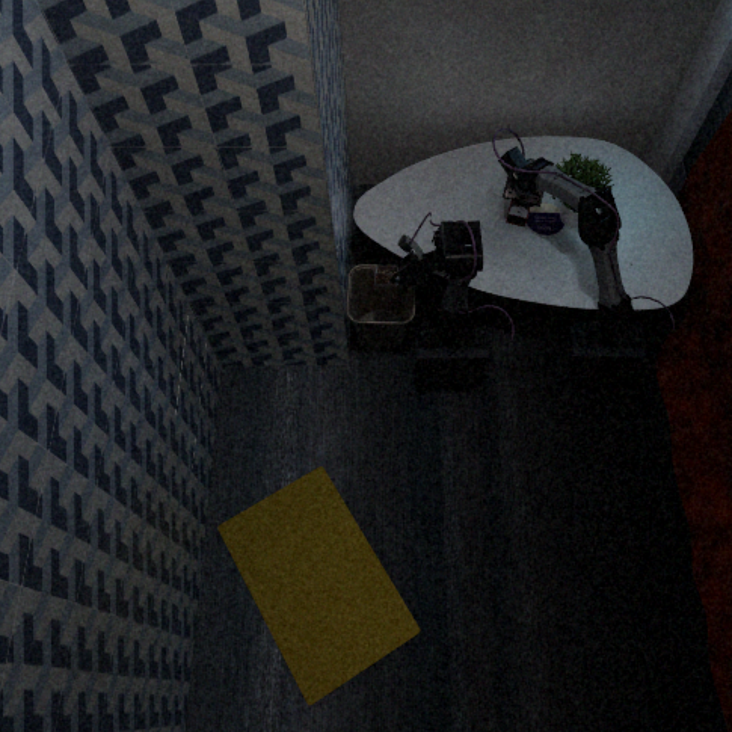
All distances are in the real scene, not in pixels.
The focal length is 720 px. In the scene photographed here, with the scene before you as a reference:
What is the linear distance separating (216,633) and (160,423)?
0.683m

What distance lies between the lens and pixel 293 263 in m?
1.847

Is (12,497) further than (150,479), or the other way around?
(150,479)

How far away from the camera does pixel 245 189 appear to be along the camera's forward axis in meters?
1.582

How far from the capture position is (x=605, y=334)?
2.030m

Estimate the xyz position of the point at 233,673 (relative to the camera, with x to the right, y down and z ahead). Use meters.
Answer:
(-0.361, 0.843, 2.029)

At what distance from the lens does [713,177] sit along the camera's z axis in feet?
6.996

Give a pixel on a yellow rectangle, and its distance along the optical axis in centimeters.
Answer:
[305, 613], 208.3 centimeters

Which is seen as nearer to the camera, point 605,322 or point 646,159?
point 605,322

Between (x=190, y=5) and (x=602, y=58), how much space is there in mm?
1502

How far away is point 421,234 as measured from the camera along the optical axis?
2.267 metres

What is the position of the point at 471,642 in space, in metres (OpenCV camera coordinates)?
(0.299, 0.775, 2.037)

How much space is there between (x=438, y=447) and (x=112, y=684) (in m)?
1.148

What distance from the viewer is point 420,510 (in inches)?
86.46

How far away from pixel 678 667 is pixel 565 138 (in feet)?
5.518

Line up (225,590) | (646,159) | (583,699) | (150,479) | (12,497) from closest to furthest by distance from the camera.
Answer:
1. (12,497)
2. (150,479)
3. (583,699)
4. (225,590)
5. (646,159)

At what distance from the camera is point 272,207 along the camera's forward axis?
1.638m

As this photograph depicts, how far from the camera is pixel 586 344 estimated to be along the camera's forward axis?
2.060 m
